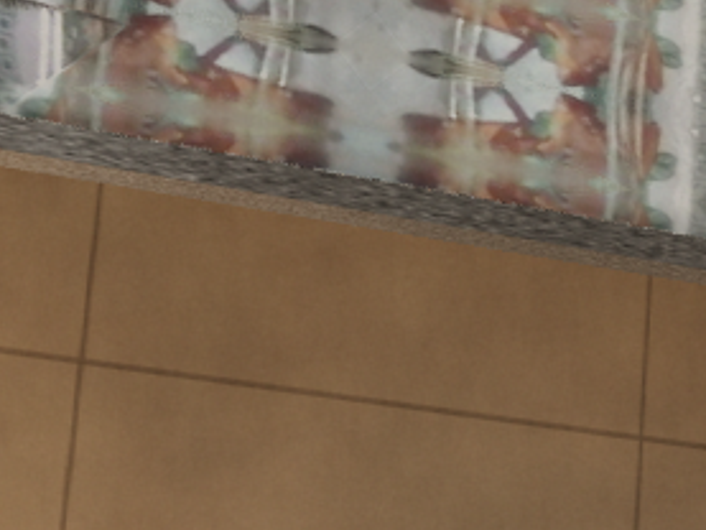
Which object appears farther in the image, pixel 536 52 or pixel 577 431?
pixel 577 431

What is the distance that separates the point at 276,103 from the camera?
1.420 meters

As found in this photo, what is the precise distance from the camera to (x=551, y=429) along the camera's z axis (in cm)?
237.5

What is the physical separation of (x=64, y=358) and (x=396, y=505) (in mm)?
360

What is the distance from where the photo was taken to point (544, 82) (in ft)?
4.890

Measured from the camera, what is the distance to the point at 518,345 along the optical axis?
7.800ft

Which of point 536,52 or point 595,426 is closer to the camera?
point 536,52

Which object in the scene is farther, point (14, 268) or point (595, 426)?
point (595, 426)

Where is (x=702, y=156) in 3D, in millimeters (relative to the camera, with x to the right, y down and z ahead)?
(229, -71, 1525)

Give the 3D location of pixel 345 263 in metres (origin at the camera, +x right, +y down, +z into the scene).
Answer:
(-0.008, -0.001, 2.325)

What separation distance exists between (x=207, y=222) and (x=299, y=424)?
21.6cm

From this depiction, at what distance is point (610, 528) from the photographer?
2.380 metres

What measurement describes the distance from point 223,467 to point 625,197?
83.9cm

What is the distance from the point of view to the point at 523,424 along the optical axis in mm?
2365

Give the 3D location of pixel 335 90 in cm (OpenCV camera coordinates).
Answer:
(-1.1, -10.7, 143.5)

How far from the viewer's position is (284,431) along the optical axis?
227.3 centimetres

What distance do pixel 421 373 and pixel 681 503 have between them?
0.314 metres

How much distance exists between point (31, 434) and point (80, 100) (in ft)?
2.831

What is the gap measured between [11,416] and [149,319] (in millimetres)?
163

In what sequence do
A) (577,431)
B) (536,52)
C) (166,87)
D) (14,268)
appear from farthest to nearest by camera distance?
(577,431), (14,268), (536,52), (166,87)

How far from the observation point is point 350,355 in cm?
231.1

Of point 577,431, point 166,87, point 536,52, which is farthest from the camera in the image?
point 577,431

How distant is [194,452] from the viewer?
2.238m
